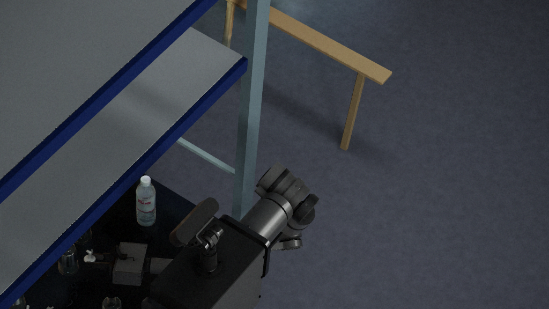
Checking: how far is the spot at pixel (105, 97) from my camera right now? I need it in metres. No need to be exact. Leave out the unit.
3.3

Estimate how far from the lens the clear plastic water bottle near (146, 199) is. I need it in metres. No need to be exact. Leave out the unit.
4.4

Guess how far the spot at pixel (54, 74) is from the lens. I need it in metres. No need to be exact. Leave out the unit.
3.3

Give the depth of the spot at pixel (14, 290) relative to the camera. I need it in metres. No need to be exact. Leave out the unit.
3.4

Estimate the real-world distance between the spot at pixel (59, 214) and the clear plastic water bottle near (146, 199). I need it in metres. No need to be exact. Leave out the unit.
0.9

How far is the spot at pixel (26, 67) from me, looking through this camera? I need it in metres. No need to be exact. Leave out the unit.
3.3

